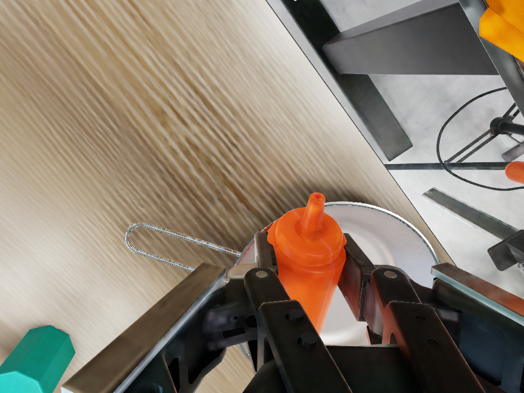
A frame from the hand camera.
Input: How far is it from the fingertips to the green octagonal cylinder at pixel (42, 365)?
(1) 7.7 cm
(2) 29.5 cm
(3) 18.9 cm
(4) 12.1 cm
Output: (3) 18.9 cm
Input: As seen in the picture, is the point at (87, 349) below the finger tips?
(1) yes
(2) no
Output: (1) yes
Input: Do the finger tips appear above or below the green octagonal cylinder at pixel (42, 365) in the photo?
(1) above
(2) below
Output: (1) above
